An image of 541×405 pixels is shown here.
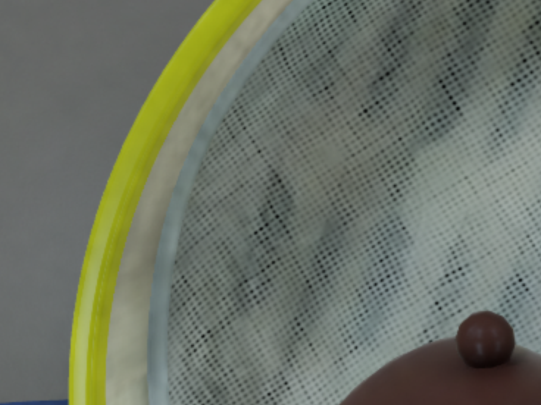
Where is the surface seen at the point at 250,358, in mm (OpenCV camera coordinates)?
(-4, 35, 179)

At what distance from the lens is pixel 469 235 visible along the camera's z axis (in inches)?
6.54

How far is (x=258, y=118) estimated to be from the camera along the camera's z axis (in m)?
0.173

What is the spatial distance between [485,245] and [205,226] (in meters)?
0.061

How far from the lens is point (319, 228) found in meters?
0.175

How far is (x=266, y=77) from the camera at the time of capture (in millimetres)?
169

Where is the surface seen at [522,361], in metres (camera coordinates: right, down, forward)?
(0.025, 0.016, 0.073)

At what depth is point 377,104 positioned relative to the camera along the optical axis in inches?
6.72

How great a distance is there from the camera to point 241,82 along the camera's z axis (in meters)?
0.163

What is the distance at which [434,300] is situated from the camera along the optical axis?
168mm

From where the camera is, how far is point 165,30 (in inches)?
10.80

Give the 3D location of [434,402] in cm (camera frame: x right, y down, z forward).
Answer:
(1.5, 1.9, 7.0)

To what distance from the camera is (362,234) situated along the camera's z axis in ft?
0.565
